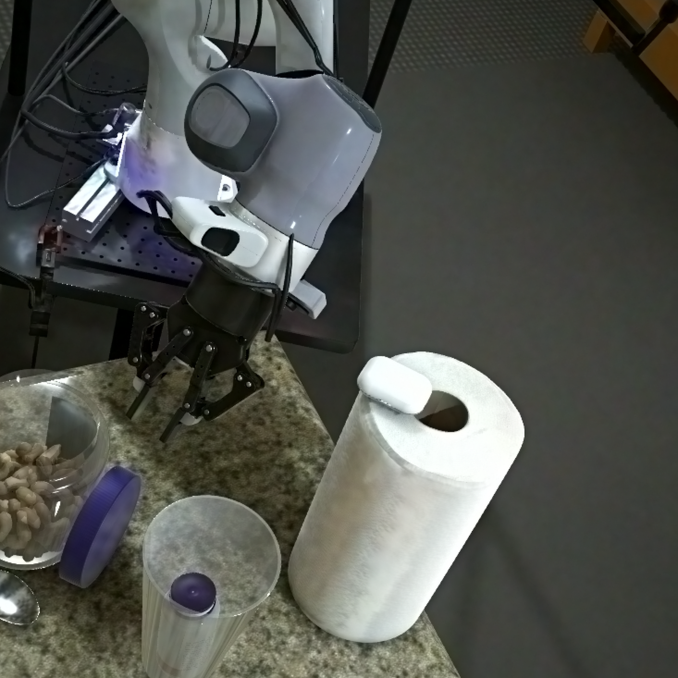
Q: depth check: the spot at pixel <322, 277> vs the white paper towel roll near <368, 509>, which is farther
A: The spot at pixel <322, 277>.
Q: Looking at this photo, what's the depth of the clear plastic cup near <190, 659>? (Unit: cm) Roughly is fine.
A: 101 cm.
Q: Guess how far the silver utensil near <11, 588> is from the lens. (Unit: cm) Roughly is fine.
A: 110 cm.
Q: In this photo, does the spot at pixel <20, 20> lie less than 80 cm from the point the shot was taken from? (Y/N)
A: N.
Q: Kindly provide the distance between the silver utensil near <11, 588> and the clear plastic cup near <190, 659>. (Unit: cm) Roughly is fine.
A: 20 cm.
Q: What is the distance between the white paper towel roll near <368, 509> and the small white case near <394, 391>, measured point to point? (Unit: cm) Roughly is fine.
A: 11 cm.
